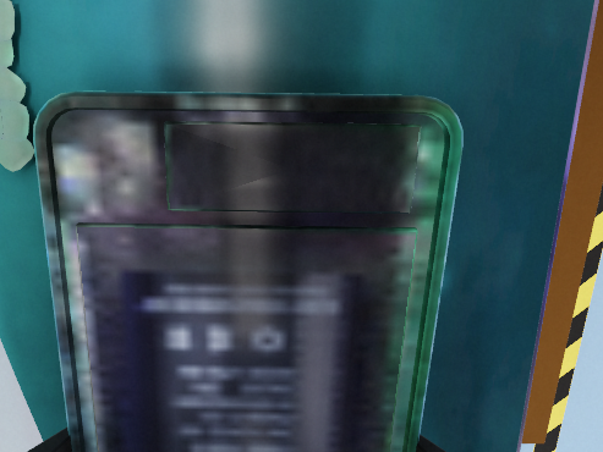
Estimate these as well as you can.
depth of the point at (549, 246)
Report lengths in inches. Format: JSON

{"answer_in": 5.1}

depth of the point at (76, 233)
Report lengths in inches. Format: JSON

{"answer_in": 3.1}

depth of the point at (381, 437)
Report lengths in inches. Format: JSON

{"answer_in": 3.9}

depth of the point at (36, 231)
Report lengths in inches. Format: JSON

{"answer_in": 4.4}

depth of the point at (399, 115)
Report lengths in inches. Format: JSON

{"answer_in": 3.2}

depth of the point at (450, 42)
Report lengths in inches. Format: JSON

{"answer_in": 4.4}

